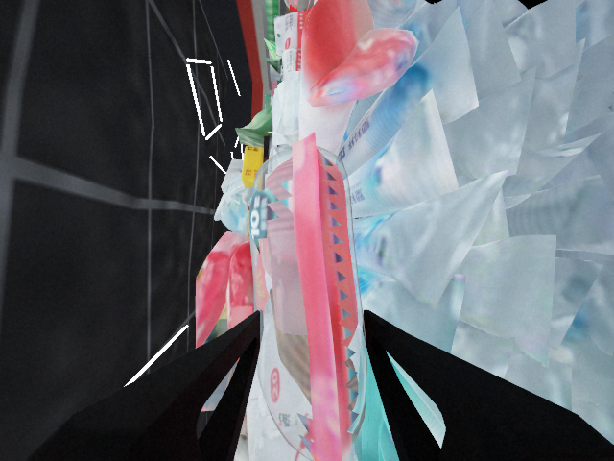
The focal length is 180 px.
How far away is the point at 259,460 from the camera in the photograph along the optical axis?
1.453ft

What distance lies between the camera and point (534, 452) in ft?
0.100

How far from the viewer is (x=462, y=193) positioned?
129 millimetres

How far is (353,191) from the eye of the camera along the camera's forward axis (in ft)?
0.759

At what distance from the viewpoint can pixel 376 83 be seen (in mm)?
129

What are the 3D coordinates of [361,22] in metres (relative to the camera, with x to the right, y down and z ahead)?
(0.048, -0.186, 0.159)

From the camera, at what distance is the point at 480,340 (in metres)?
0.166

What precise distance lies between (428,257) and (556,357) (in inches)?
8.19

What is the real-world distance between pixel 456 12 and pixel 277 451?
799 millimetres

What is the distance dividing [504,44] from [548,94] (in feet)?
0.230

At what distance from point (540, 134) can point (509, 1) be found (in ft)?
0.406

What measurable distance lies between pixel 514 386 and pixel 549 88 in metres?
0.286

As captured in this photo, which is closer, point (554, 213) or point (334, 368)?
point (334, 368)

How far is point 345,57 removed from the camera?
15.5cm

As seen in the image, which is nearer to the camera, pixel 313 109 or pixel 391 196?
pixel 391 196

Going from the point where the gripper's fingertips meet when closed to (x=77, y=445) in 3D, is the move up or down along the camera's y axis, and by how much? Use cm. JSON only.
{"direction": "up", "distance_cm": 1.6}

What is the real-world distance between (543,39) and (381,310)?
0.311 meters

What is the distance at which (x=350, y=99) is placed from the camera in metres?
0.140

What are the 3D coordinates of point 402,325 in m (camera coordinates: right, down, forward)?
(0.084, 0.083, 0.157)

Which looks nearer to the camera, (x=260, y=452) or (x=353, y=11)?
(x=353, y=11)

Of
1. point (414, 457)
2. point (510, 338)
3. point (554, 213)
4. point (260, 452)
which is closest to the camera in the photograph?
point (414, 457)

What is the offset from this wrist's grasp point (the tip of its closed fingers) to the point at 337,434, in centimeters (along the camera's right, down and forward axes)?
(0.8, 2.3, -4.1)

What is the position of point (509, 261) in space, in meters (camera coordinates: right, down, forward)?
(0.154, 0.024, 0.135)

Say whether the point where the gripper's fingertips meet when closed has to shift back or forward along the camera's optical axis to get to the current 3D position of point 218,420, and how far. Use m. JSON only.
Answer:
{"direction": "back", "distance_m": 0.037}

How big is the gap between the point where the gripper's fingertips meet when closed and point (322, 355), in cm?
3.3

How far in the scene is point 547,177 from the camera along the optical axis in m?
0.159

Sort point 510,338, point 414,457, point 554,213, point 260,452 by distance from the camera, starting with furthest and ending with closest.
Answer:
point 260,452
point 554,213
point 510,338
point 414,457
